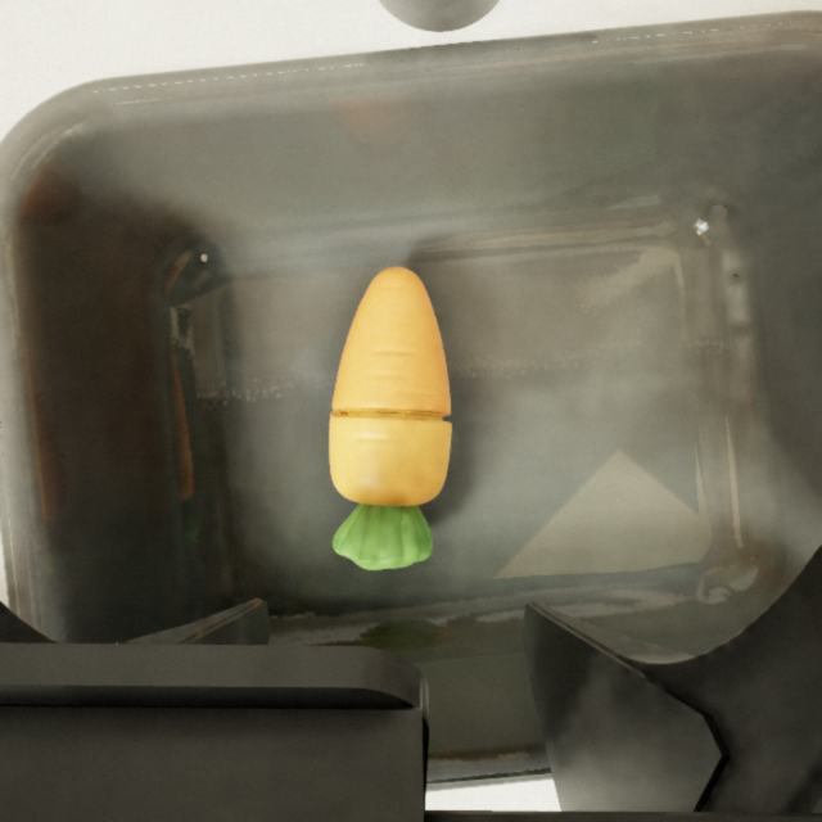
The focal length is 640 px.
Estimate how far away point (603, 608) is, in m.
0.213
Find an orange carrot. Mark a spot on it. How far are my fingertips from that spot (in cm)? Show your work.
Where the fingertips would meet: at (396, 614), depth ≈ 16.0 cm
Orange carrot: at (398, 348), depth ≈ 18.3 cm
Ahead = object depth − fingertip depth = 18.3 − 16.0 = 2.3 cm
Right of the fingertips ≈ 0.0 cm
Down from the fingertips ≈ -6.9 cm
Distance = √(ahead² + right² + down²) = √(2.3² + 0.0² + (-6.9)²) = 7.3 cm
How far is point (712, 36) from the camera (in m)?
0.152
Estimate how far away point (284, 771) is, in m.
0.036
